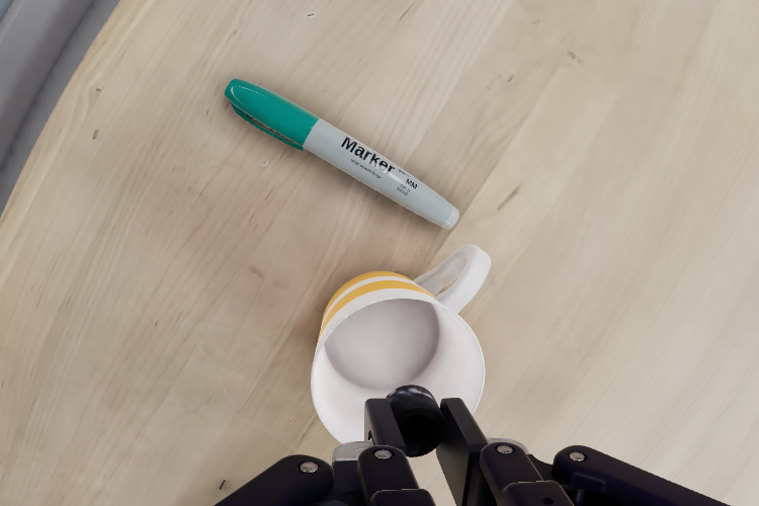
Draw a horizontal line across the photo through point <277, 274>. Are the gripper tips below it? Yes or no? Yes.
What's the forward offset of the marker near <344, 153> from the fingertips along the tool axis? 10.0 cm more.
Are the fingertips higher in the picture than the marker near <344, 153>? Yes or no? No.
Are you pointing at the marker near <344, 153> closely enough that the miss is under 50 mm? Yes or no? No.
